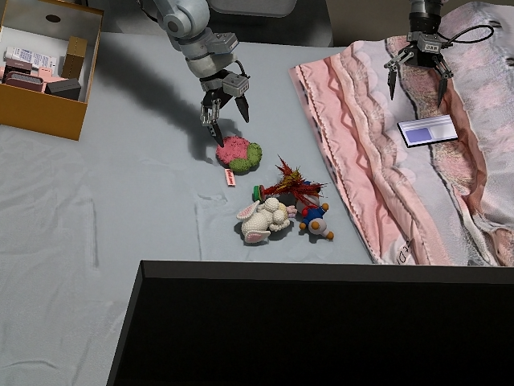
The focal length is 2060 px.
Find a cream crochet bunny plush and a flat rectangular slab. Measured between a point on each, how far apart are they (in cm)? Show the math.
Cream crochet bunny plush: pixel (265, 218), depth ≈ 429.6 cm
Flat rectangular slab: pixel (430, 125), depth ≈ 449.0 cm
Offset in the image plane ≈ 41.3 cm
Depth offset = 449.0 - 429.6 = 19.4 cm
Straight-line distance = √(offset in the image plane² + depth offset²) = √(41.3² + 19.4²) = 45.6 cm
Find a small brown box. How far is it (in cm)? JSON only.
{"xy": [74, 65], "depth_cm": 445.5}
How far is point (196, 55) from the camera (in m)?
4.30
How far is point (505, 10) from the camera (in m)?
4.58
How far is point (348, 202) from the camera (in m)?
4.43
